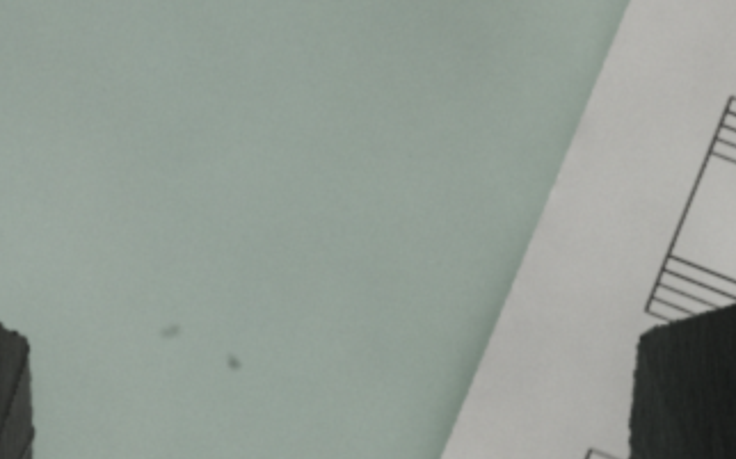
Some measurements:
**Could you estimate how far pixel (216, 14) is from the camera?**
~19.5 centimetres.

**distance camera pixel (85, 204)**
~19.2 centimetres.

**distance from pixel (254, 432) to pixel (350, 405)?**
~1.2 centimetres.

